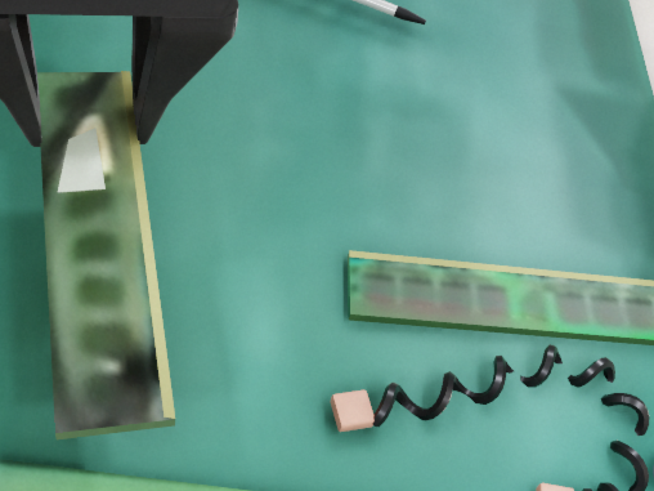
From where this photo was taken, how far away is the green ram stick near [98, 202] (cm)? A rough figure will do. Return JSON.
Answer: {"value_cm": 29}
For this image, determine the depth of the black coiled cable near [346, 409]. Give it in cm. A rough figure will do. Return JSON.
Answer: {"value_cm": 30}
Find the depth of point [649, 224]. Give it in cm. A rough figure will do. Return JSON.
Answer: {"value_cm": 38}
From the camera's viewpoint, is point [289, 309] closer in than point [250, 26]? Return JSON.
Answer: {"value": true}
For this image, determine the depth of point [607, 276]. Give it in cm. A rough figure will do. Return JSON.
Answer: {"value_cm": 36}
